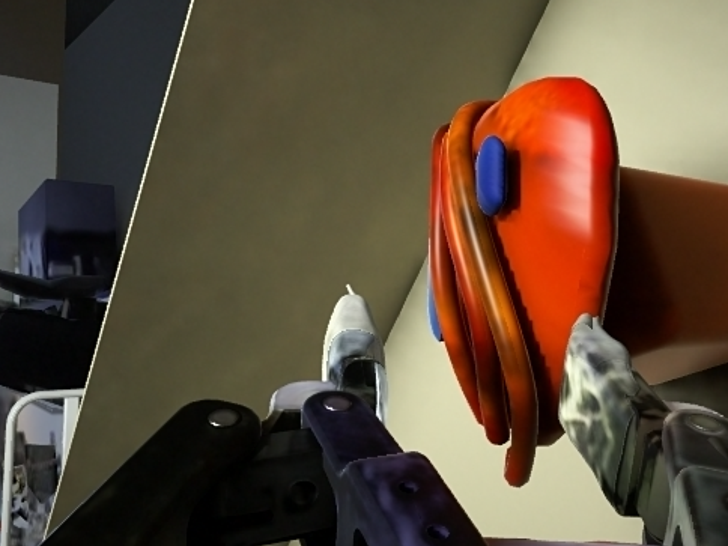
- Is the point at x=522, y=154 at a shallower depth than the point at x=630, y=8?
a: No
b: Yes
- b
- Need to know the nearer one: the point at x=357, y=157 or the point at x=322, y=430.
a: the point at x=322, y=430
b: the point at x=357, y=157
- a
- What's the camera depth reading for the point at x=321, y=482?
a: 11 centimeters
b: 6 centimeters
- a
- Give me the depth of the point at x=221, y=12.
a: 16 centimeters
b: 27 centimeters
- b
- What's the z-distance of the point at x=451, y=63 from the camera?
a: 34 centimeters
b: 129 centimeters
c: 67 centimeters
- a
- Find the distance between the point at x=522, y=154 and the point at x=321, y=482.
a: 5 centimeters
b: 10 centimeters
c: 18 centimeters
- b
